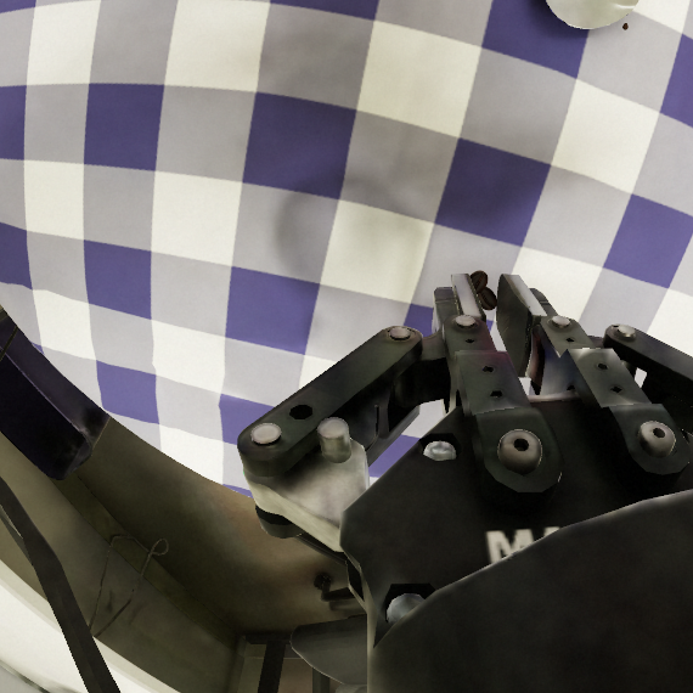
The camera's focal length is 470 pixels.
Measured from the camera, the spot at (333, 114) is 18 centimetres away.
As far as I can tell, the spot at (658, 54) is 14 centimetres from the camera.
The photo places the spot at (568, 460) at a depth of 8 centimetres.
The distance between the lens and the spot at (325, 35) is 16 centimetres.
